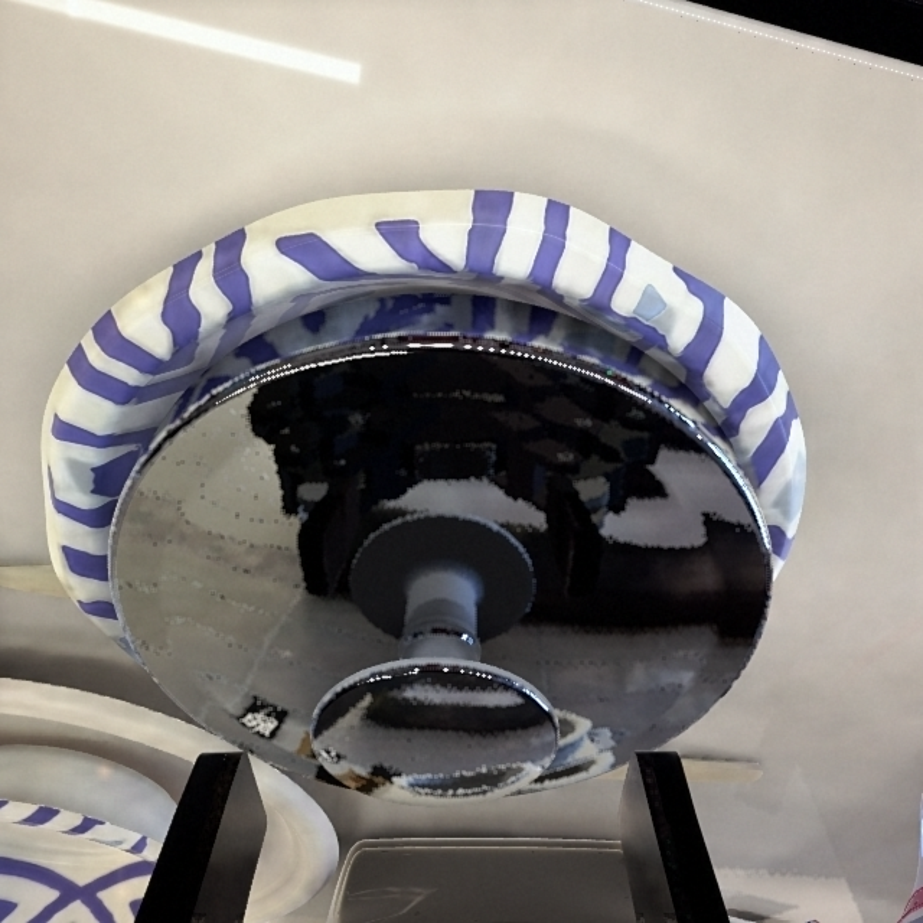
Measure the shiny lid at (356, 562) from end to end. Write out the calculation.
Real size ≈ 11.8 cm
Edge pixels: (115, 609), (752, 487)
Size in pixels = sqrt((752 - 115)^2 + (609 - 487)^2) = 649 px
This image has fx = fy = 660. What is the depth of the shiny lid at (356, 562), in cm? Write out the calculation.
Depth = focal length * real size / size in pixels = 660 * 11.8 / 649 = 12.0 cm
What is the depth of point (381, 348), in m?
0.10
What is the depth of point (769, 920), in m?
0.38
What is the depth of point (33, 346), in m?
0.15
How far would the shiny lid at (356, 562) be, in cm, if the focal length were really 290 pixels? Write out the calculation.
Depth = focal length * real size / size in pixels = 290 * 11.8 / 649 = 5.3 cm
